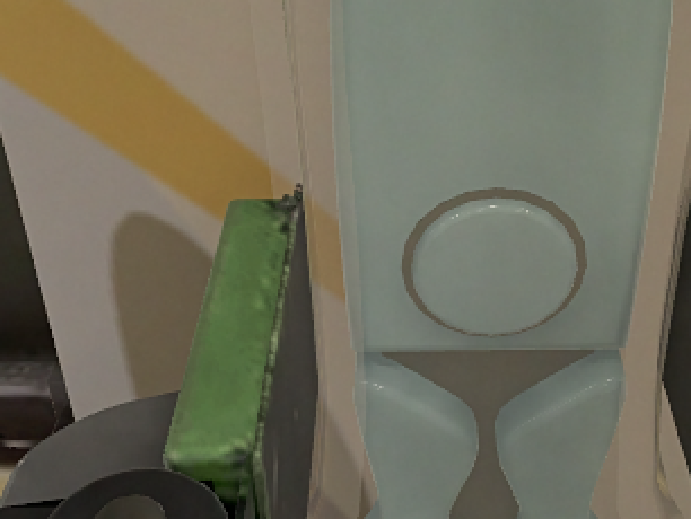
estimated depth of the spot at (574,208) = 103 mm
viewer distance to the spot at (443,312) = 109 mm
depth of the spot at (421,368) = 120 mm
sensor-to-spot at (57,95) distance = 106 mm
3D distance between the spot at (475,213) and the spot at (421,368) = 24 mm
